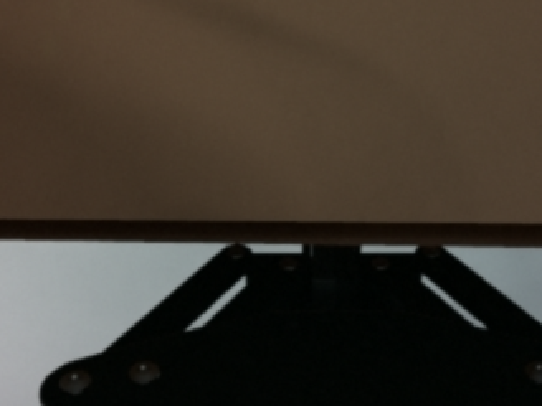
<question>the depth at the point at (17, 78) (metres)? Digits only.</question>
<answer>0.148</answer>
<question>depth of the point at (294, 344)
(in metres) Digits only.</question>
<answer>0.143</answer>
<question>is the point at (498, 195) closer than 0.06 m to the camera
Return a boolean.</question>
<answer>False</answer>
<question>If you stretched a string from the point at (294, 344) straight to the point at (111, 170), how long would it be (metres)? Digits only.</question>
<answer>0.041</answer>
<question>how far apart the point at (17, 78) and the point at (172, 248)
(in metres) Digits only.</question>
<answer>0.262</answer>
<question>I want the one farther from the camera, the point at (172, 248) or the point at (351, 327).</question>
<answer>point at (172, 248)</answer>
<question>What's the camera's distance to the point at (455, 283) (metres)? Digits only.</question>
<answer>0.160</answer>
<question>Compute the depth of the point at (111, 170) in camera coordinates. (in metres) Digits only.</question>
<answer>0.149</answer>
